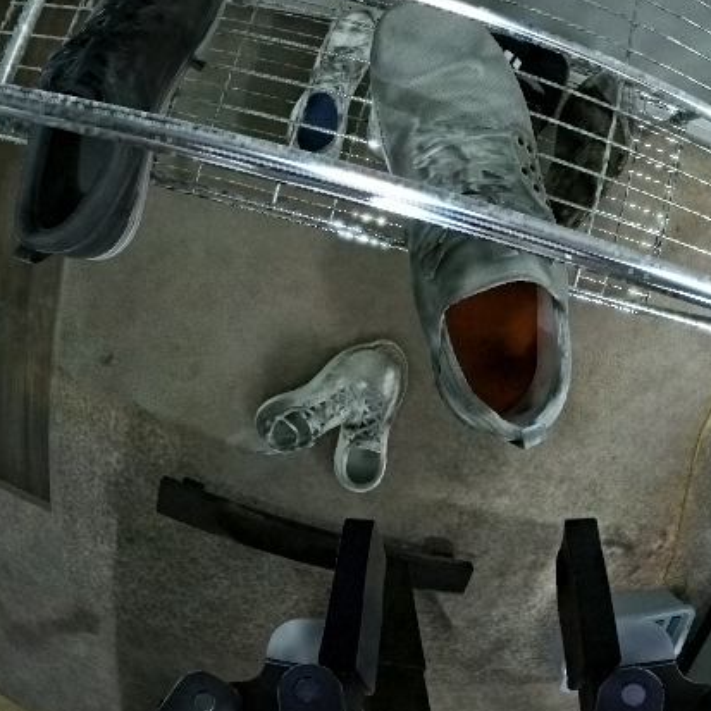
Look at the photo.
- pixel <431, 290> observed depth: 0.263 meters
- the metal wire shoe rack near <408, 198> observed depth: 0.073 meters
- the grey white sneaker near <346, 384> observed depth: 0.898 meters
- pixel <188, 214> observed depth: 0.922 meters
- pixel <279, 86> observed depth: 0.867 meters
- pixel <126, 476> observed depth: 1.038 meters
